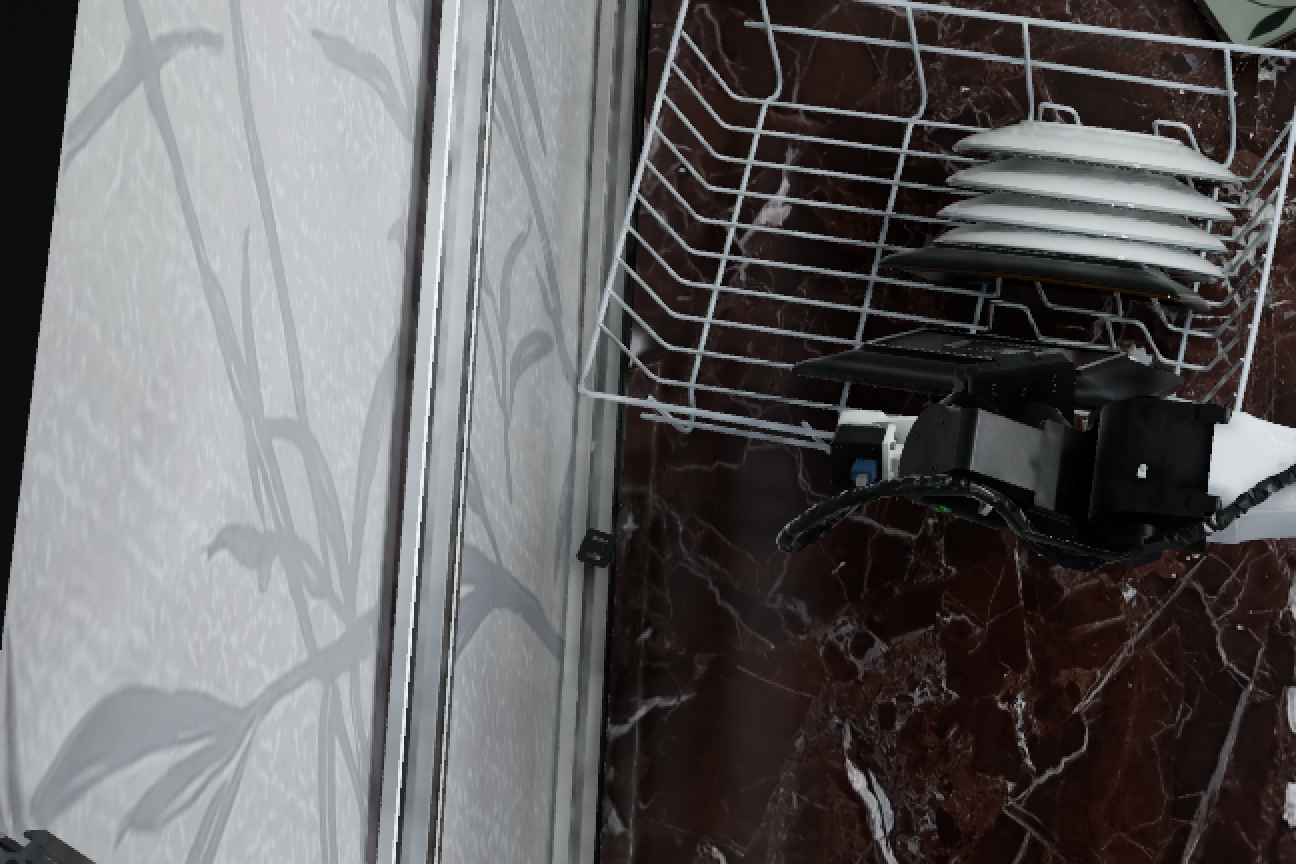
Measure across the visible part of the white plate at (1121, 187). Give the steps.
Physical span ≈ 16.8 cm
Opposite edges: (968, 168), (1215, 201)
Apparent span = √((1215 − 968)² + (201 − 168)²) = 249 px
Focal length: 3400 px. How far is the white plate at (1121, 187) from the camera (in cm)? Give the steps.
Depth = focal length × physical span / apparent span = 3400 × 16.8 / 249 = 229.4 cm
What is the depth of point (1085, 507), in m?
1.898
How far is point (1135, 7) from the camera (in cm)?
248.4
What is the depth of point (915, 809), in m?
2.292
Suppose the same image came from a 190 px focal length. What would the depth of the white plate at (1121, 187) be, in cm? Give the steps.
Depth = focal length × physical span / apparent span = 190 × 16.8 / 249 = 12.8 cm
